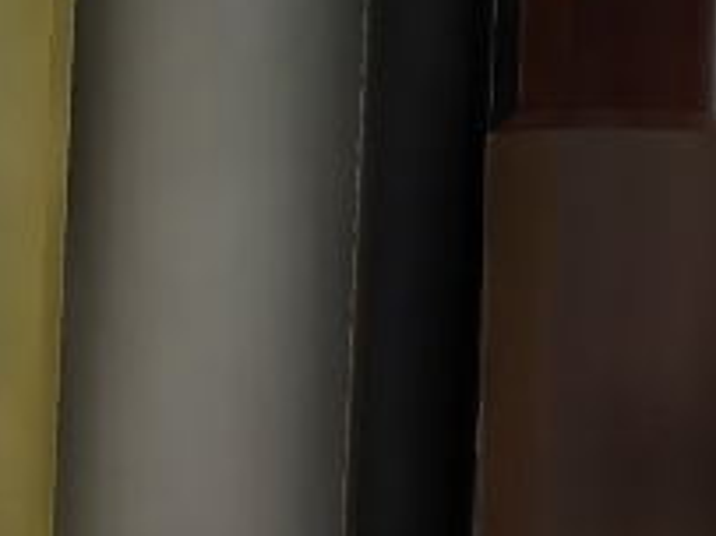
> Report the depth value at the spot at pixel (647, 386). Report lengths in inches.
4.0 inches.
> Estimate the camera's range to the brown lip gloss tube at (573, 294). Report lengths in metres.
0.101 metres.
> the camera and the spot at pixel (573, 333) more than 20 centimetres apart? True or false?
False.
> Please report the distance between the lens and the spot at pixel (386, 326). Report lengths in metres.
0.110 metres.
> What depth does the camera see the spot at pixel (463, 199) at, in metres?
0.110 metres.
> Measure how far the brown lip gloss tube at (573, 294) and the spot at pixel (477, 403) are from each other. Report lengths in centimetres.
1.3 centimetres.
